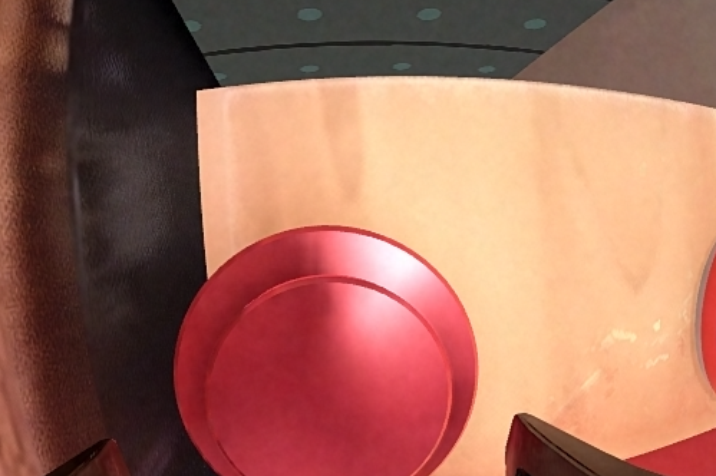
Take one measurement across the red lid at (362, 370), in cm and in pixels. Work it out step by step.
Actual size ~ 9.4 cm
Edge pixels: (173, 370), (479, 370)
Size in pixels = 479 - 173 = 306 px
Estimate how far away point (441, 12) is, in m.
0.29
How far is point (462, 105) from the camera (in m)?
0.15
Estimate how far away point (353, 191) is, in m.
0.15
